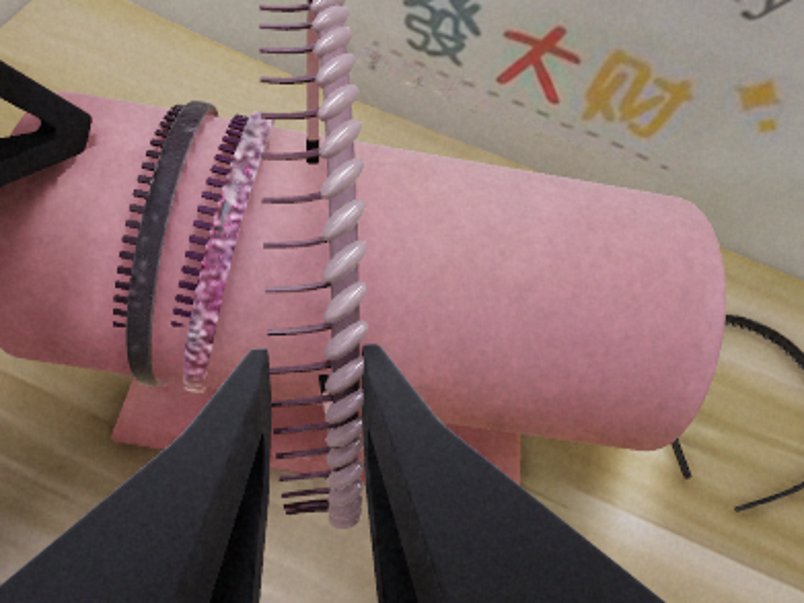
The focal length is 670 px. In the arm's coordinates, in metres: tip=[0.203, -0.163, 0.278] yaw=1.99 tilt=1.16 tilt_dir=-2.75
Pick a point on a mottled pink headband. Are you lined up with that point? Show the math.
Mottled pink headband: pixel (202, 338)
Spot straight below the gripper: (283, 598)
Offset right in the picture ≈ -0.034 m
Offset up in the picture ≈ 0.062 m
Picture right, in the arm's axes = (cos(yaw), sin(yaw)) = (cos(1.99), sin(1.99)) = (-0.407, 0.913)
Picture up, in the arm's axes = (-sin(yaw), cos(yaw)) = (-0.913, -0.407)
Move = offset right · picture right + offset up · picture up = -0.034 · (-0.407, 0.913) + 0.062 · (-0.913, -0.407) = (-0.043, -0.056) m
New position = tip + move = (0.203, -0.163) + (-0.043, -0.056) = (0.160, -0.219) m
Distance to move = √((-0.043)² + (-0.056)²) = 0.071 m
Lined up (within 0.02 m)? 0.071 ≥ 0.02, so no
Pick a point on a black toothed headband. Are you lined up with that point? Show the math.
Black toothed headband: pixel (144, 254)
Spot straight below the gripper: (283, 598)
Offset right in the picture ≈ -0.053 m
Offset up in the picture ≈ 0.083 m
Picture right, in the arm's axes = (cos(yaw), sin(yaw)) = (cos(1.99), sin(1.99)) = (-0.407, 0.913)
Picture up, in the arm's axes = (-sin(yaw), cos(yaw)) = (-0.913, -0.407)
Move = offset right · picture right + offset up · picture up = -0.053 · (-0.407, 0.913) + 0.083 · (-0.913, -0.407) = (-0.054, -0.082) m
New position = tip + move = (0.203, -0.163) + (-0.054, -0.082) = (0.149, -0.245) m
Distance to move = √((-0.054)² + (-0.082)²) = 0.098 m
Lined up (within 0.02 m)? 0.098 ≥ 0.02, so no
